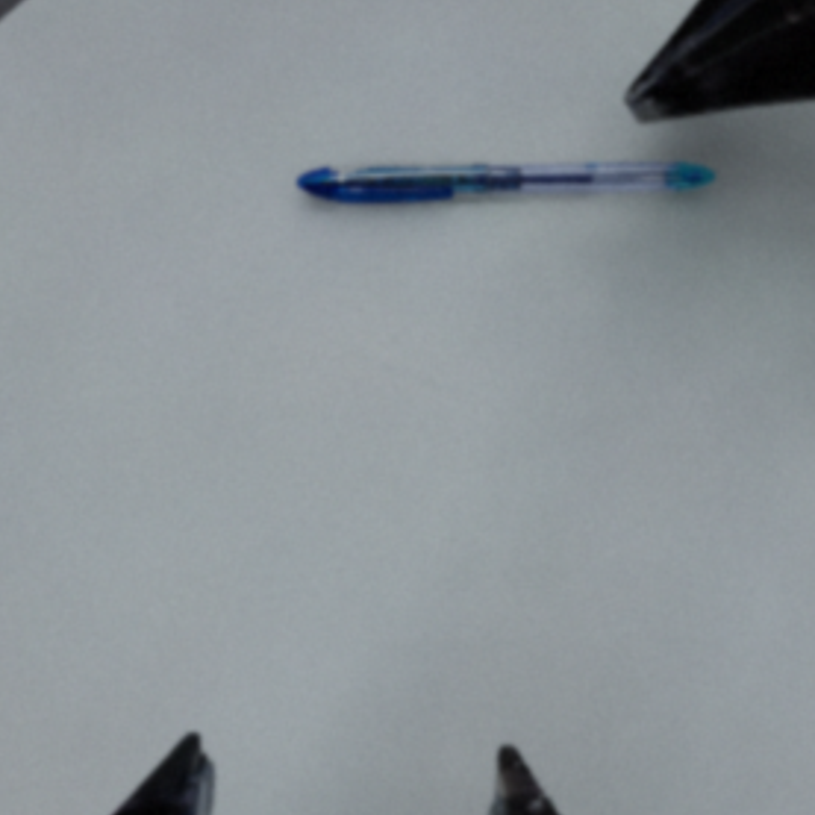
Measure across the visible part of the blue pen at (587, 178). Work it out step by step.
Physical span ≈ 8.3 cm
Edges: (488, 178), (714, 178)
Apparent span = 714 − 488 = 226 px
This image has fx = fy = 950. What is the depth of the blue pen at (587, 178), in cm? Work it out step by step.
Distance from the camera = focal length × physical span / apparent span = 950 × 8.3 / 226 = 34.9 cm
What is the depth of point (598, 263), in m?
0.33
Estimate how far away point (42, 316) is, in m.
0.30
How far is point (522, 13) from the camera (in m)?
0.40
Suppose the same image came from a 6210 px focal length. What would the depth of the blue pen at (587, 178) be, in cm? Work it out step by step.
Distance from the camera = focal length × physical span / apparent span = 6210 × 8.3 / 226 = 228.1 cm
